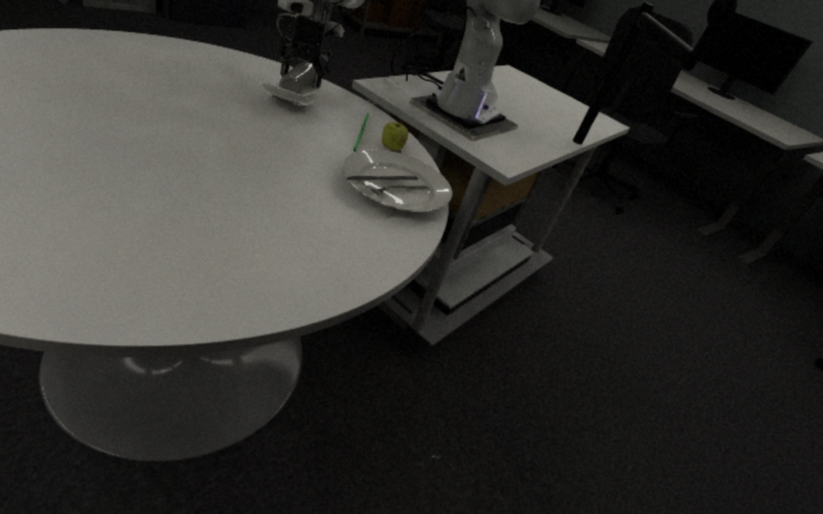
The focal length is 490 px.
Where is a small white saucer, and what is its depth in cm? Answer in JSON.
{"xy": [275, 94], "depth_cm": 125.3}
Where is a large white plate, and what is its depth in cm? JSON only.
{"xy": [440, 193], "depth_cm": 113.1}
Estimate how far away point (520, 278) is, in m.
2.13
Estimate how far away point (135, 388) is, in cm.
133.5
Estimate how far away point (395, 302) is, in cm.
179.3
